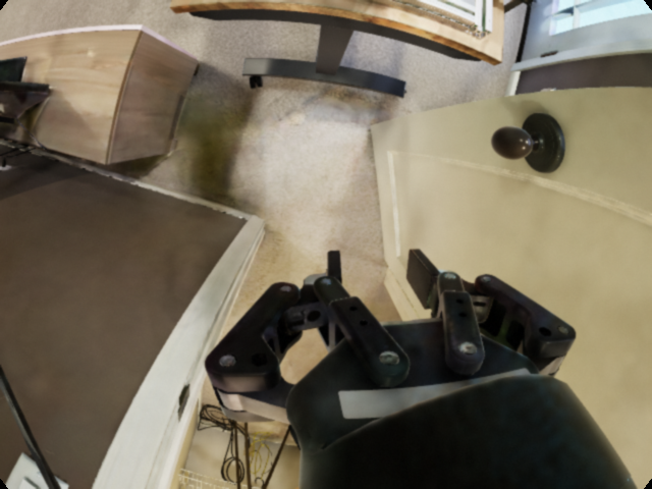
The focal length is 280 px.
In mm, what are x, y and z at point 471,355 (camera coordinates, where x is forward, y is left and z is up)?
(69, -42, -32)

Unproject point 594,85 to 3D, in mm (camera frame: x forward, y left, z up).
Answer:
(496, -903, 536)

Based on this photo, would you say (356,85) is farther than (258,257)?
No

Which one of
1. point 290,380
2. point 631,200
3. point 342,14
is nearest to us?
point 631,200

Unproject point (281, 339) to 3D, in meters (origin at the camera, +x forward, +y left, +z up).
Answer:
(0.119, 0.020, -0.043)

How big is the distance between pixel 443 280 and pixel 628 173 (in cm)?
20.9

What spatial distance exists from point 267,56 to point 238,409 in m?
1.175

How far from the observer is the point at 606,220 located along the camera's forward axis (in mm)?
166

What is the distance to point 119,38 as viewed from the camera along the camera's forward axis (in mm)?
462

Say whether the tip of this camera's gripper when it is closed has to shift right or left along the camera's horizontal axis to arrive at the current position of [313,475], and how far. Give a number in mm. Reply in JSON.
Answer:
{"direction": "left", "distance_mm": 32}

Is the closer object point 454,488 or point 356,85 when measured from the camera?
point 454,488

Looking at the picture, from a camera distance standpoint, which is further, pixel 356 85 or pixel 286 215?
pixel 286 215

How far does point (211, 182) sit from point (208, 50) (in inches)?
22.79

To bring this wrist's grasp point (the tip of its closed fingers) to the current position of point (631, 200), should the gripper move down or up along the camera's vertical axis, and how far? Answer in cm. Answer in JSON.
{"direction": "up", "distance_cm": 4.8}

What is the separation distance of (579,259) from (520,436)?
30.8 cm

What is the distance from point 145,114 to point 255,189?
1.771 ft

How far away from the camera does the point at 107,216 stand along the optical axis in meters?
0.673

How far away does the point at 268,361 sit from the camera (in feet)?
0.252

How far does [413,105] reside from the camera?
1.013 meters

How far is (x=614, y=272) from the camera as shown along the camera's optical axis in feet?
0.524

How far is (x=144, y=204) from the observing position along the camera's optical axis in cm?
85.8

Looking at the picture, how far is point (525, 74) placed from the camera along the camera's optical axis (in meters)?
0.862

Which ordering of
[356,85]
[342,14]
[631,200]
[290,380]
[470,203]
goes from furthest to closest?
[290,380] → [356,85] → [470,203] → [342,14] → [631,200]

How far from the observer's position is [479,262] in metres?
0.447

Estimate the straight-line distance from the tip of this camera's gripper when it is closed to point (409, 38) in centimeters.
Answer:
46.8

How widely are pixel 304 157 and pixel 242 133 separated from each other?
10.58 inches

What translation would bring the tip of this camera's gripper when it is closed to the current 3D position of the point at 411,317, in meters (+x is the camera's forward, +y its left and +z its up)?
(0.756, -0.272, -0.248)
